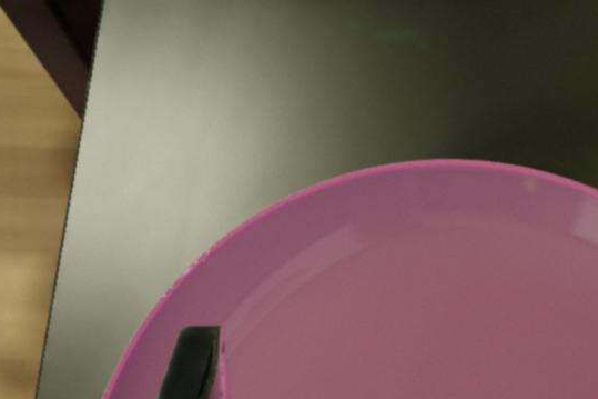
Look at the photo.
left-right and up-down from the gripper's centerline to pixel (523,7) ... 33 mm right, 16 mm up
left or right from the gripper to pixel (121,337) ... left
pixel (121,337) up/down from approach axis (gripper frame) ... 56 mm down
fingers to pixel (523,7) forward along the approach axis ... 161 mm
